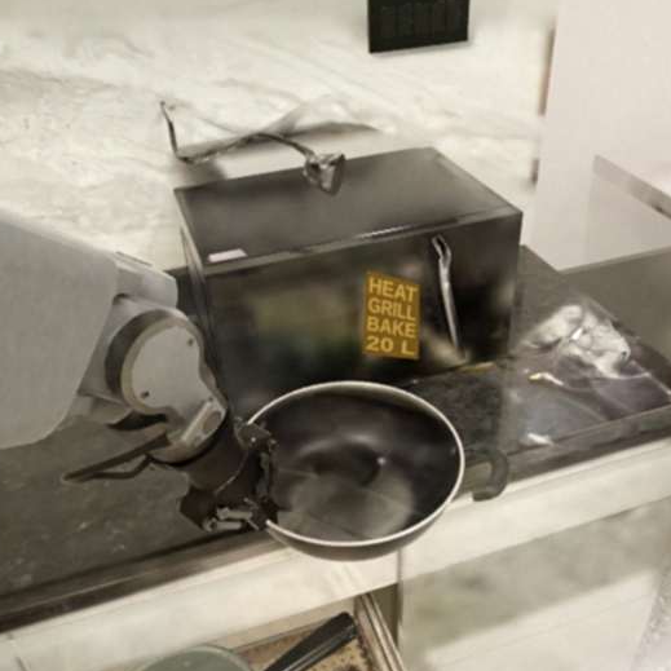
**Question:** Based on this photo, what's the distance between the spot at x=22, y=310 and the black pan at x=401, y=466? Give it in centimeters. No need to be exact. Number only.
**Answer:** 55

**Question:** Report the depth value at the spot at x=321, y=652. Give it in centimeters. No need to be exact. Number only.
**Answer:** 99

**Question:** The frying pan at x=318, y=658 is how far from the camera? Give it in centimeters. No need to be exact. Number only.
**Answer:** 100

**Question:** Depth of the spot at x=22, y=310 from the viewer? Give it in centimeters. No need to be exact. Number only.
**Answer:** 26

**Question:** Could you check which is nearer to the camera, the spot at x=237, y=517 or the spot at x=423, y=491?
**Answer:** spot at x=237, y=517

